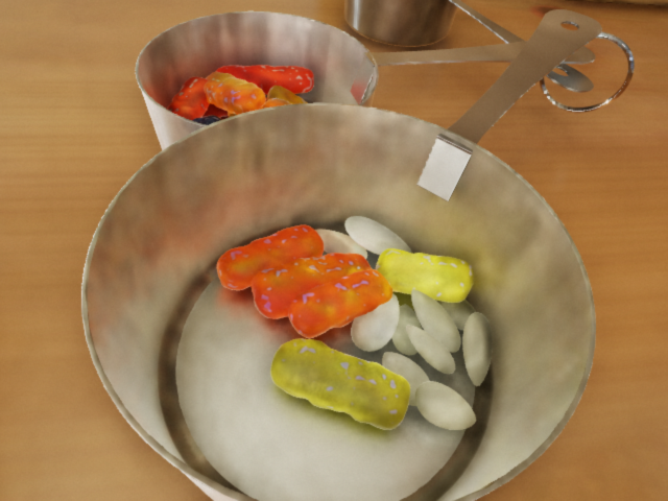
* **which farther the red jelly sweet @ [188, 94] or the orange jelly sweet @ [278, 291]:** The red jelly sweet.
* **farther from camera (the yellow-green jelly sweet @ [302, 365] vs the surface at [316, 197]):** The surface at [316, 197].
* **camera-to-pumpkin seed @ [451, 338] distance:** 4.0 inches.
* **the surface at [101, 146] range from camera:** 5.8 inches.
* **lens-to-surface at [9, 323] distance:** 4.0 inches.
